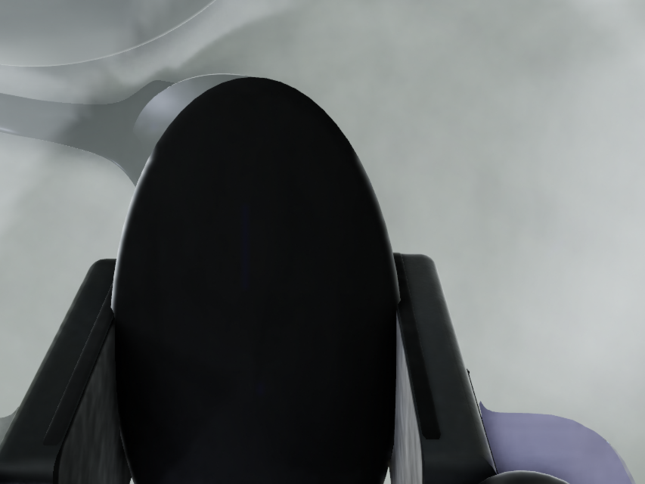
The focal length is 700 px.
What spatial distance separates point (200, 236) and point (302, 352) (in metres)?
0.017

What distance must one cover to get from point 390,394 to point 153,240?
32 mm

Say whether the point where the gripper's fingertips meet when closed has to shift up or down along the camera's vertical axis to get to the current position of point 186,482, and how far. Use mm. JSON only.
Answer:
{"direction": "down", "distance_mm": 17}

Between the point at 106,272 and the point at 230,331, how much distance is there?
20mm

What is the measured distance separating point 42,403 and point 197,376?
0.017 m

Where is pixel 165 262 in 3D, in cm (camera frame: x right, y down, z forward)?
(-1.7, 0.2, 7.7)

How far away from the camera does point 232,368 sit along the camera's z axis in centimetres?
7.7

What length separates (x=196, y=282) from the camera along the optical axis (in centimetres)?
7.7

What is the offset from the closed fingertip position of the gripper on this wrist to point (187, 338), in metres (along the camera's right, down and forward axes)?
(-0.007, 0.001, -0.021)

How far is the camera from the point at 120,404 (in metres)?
0.079

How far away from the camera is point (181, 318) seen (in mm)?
77

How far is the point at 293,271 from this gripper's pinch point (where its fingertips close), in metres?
0.023

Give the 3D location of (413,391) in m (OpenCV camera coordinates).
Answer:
(0.009, 0.014, 0.068)

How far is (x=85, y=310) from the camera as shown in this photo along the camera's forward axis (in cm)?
8.0

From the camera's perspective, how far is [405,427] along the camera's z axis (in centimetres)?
7.2

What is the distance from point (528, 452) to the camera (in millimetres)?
65

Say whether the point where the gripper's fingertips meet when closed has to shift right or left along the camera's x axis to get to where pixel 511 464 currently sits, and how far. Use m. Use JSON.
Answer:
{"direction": "right", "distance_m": 0.025}

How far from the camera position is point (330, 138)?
77mm

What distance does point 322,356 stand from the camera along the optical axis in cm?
7.7

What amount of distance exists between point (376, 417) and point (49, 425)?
0.115 ft

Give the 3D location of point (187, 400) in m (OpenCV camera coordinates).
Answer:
(-0.015, 0.018, 0.078)
